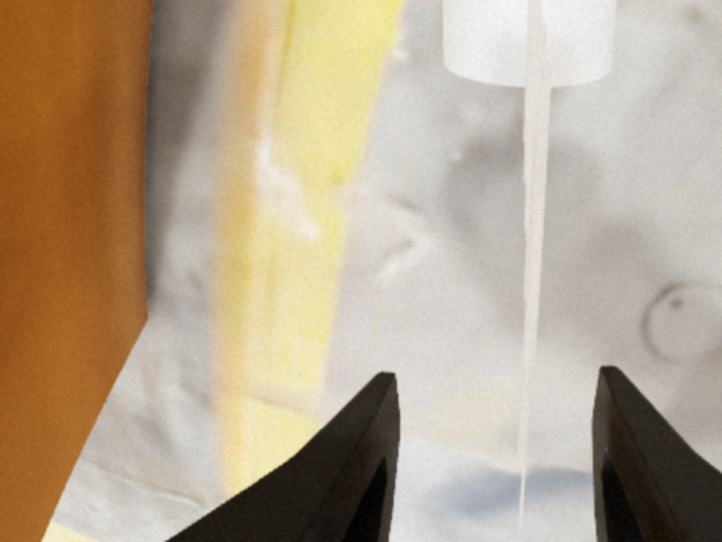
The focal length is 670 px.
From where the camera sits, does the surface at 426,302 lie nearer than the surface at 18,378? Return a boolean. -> false
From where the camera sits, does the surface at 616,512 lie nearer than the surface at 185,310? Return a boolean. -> true
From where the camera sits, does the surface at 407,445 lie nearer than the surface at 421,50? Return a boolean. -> false
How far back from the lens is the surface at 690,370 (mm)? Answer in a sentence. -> The surface at 690,370 appears at a camera distance of 544 millimeters.
